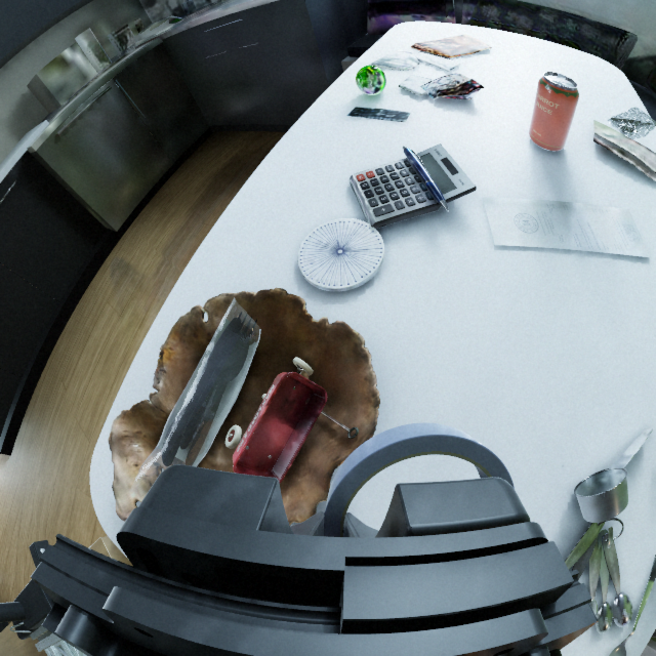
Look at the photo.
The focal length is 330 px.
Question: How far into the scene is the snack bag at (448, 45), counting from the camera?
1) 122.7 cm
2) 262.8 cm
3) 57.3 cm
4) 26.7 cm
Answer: 3

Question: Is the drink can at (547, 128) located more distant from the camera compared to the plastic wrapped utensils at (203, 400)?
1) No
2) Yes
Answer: 2

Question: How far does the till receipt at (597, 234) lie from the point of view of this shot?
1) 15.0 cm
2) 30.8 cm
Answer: 2

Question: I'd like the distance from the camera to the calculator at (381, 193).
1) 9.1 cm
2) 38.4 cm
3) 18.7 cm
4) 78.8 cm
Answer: 2

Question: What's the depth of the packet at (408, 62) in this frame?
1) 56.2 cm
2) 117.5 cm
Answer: 1

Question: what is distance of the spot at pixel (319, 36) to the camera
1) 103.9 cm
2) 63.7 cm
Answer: 1

